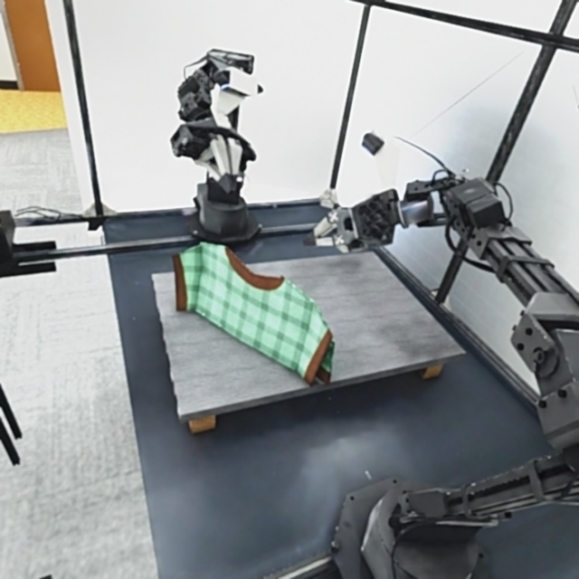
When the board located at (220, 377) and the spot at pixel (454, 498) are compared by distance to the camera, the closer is the spot at pixel (454, 498).
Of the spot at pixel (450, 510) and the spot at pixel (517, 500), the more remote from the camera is the spot at pixel (450, 510).
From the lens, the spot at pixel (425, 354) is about 0.821 m away.
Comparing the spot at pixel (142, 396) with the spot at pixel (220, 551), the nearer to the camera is the spot at pixel (220, 551).
